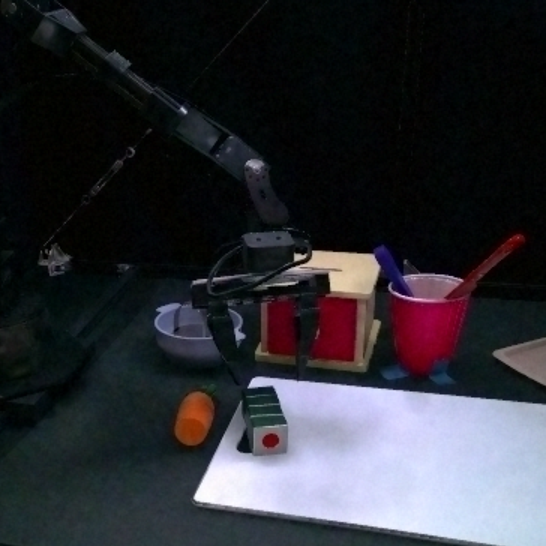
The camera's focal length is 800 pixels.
| the sushi slice at (261, 431) distance from the pink container at (423, 323) | 11 inches |
| depth reading for the pink container at (423, 323) | 38 inches |
